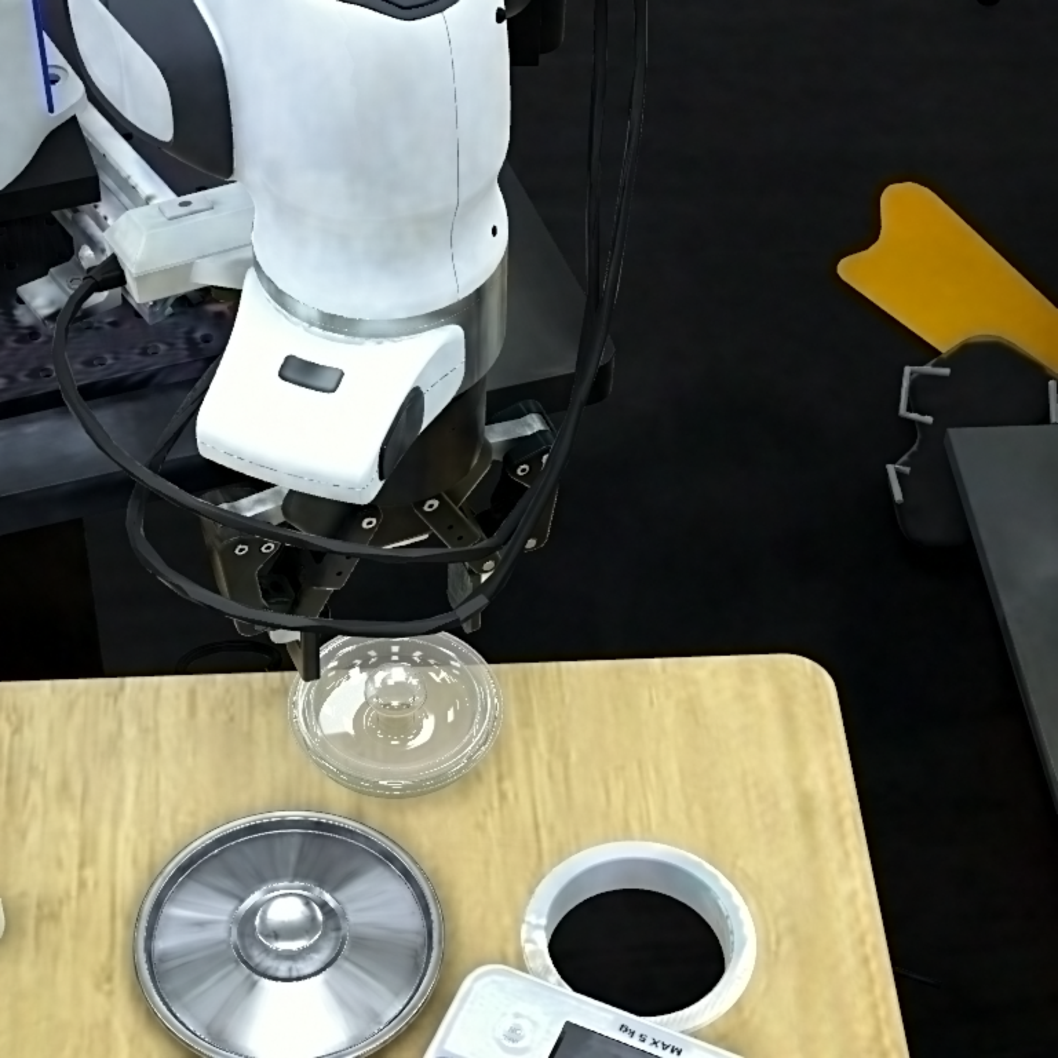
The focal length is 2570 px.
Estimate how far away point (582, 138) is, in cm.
251.3
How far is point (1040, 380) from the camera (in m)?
2.252
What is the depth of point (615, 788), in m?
1.062
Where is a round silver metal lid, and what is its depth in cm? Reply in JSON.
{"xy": [298, 974], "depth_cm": 98.5}
